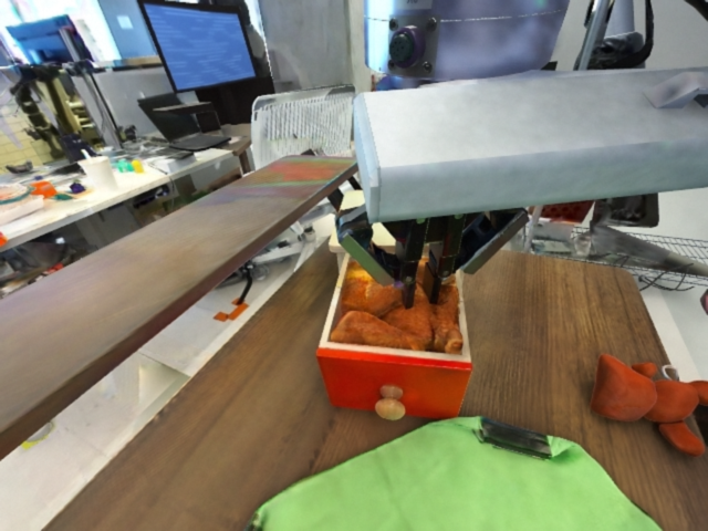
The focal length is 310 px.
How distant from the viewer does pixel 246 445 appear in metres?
0.269

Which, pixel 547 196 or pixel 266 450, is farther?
pixel 266 450

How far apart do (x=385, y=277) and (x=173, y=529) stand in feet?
0.784

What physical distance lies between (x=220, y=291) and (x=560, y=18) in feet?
5.417

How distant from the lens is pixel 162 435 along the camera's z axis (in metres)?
0.281

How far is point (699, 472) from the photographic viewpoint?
0.230 m

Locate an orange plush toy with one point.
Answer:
(664, 404)

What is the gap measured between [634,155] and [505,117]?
1.48 inches

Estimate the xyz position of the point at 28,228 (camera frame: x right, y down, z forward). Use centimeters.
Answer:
(-94.1, -10.7, 89.3)

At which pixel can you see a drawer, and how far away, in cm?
(438, 389), 24.1 cm

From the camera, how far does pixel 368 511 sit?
0.729 feet

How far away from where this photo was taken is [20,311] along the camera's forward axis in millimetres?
239

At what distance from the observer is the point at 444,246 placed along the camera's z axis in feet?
0.708

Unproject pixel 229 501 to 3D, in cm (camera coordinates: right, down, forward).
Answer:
(-9.5, 18.0, 23.5)

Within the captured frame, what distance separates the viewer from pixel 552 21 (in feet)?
0.384

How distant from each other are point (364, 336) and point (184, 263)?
0.567 feet

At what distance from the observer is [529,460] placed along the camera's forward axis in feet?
0.787

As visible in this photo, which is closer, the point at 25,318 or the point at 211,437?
the point at 25,318

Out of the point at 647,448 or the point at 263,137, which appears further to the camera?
the point at 263,137
